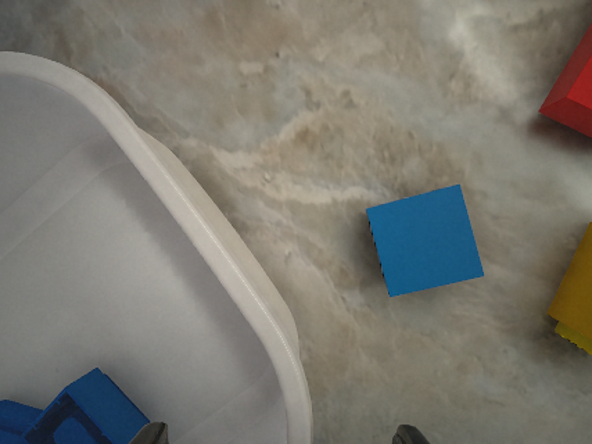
So which is further, the spot at (158, 393) or the spot at (549, 342)?

spot at (158, 393)

I'd like the distance from the camera to the blue toy brick seen at (408, 260). Answer in centimeters. Leave out the unit.

13.1

So how far away from us is the spot at (391, 117) in this picture in centimeters? Leave out the unit.

15.4

how far away is the spot at (498, 300) from the camera in this shot
Answer in centimeters. Leave out the unit.

15.0

